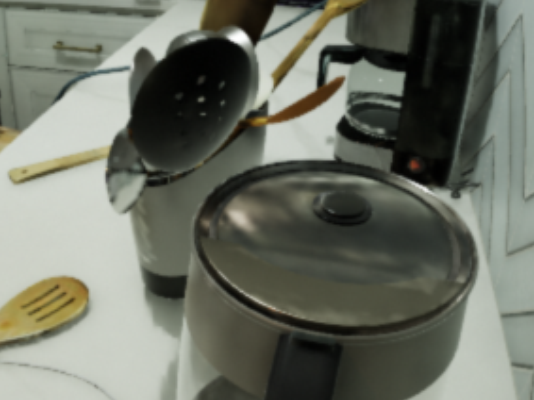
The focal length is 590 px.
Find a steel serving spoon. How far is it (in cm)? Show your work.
Location: (117, 176)
Opposite edges: (127, 128), (127, 211)
Span in pixels = 211 - 128 = 83 px
Physical span: about 5.7 cm
Distance = focal length * physical span / span in pixels = 590 * 5.7 / 83 = 40.5 cm
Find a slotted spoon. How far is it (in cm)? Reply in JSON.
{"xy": [166, 83], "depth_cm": 27.9}
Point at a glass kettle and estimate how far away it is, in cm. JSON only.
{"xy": [317, 329], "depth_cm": 20.4}
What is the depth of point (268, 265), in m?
0.230
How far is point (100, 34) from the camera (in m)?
1.627
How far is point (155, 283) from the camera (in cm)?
52.9
